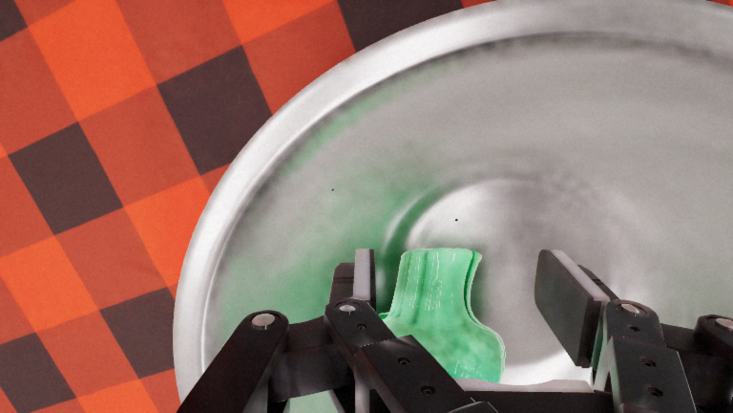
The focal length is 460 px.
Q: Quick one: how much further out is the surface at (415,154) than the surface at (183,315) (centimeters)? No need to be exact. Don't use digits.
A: four centimetres
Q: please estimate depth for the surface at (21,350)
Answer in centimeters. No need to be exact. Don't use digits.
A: twenty-four centimetres
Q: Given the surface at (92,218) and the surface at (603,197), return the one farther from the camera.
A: the surface at (92,218)
